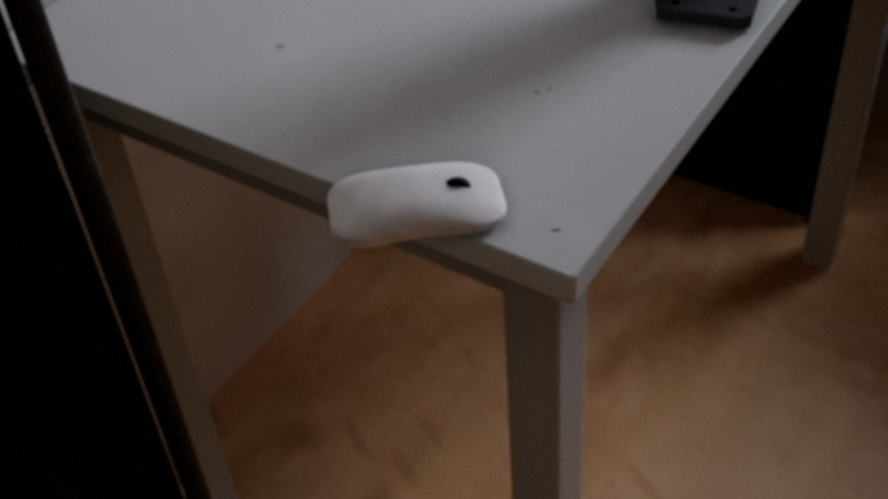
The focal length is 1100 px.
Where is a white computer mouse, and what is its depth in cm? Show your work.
Pixel: (419, 209)
Edges: (329, 215), (502, 190)
Size in the image = √((502 - 329)² + (215 - 190)²) = 175 px
Physical size ≈ 10.5 cm
Distance from the camera = focal length · physical size / size in the image = 1100 · 10.5 / 175 = 66.0 cm
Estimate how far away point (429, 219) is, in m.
0.64
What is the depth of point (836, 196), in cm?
147.6
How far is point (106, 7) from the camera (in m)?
0.90
